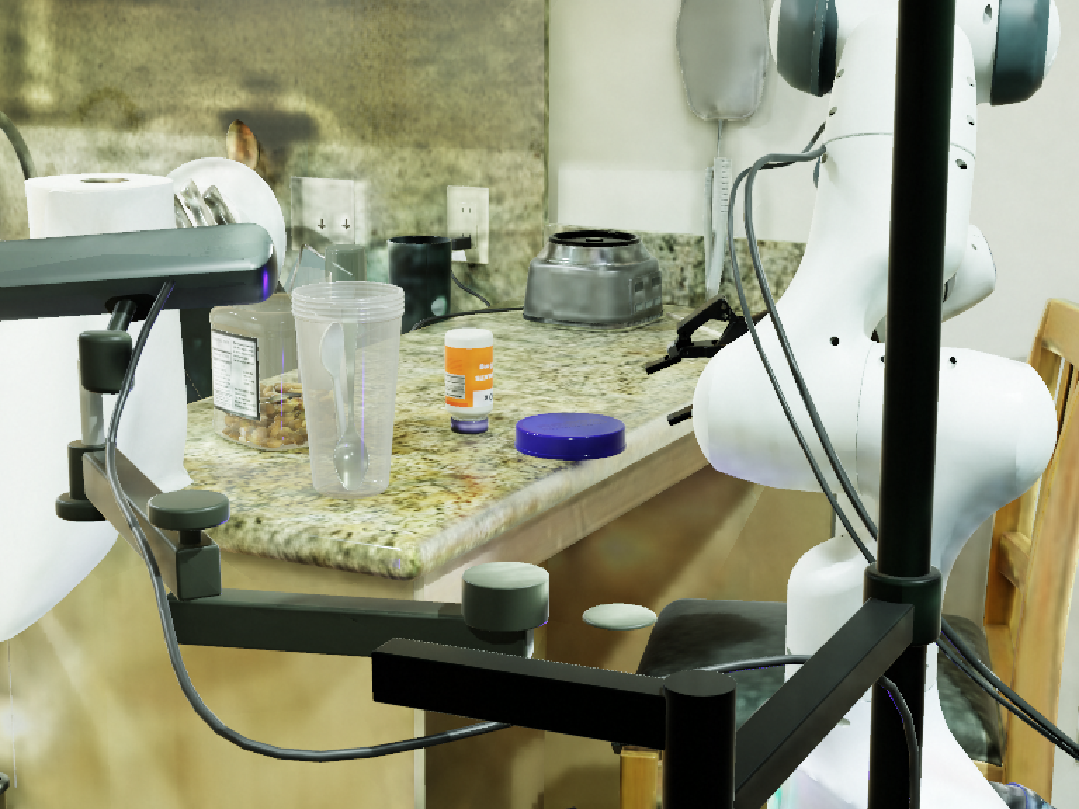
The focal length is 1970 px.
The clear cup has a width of 0.08 meters.
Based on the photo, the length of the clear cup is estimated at 0.21 meters.
